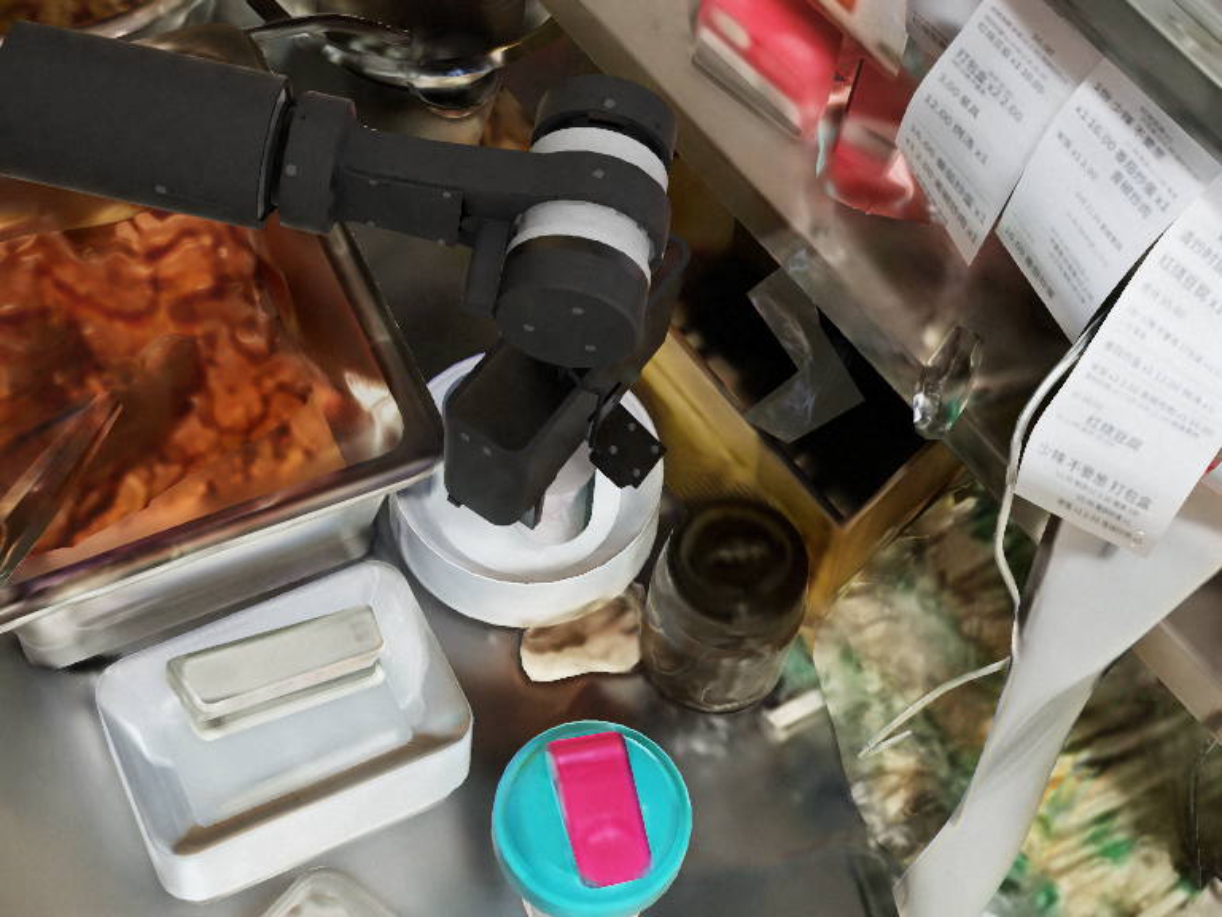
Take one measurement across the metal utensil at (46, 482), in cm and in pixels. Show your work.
Real span ≈ 2.5 cm
Endpoints: (28, 468), (68, 498)
Apparent span = √((68 − 28)² + (498 − 468)²) = 50 px
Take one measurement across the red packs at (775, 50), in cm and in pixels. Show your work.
Real span ≈ 4.6 cm
Endpoints: (747, 81), (816, 8)
Apparent span = √((816 − 747)² + (81 − 8)²) = 100 px
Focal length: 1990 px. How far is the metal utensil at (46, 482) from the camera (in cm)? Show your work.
Depth = focal length × real span / apparent span = 1990 × 2.5 / 50 = 99.5 cm
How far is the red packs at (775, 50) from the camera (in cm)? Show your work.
Depth = focal length × real span / apparent span = 1990 × 4.6 / 100 = 91.5 cm
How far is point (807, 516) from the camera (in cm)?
103.3
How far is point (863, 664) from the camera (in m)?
1.085
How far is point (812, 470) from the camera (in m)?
1.179
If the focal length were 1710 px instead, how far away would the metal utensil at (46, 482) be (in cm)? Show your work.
Depth = focal length × real span / apparent span = 1710 × 2.5 / 50 = 85.5 cm
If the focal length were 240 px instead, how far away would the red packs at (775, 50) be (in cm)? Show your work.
Depth = focal length × real span / apparent span = 240 × 4.6 / 100 = 11.0 cm
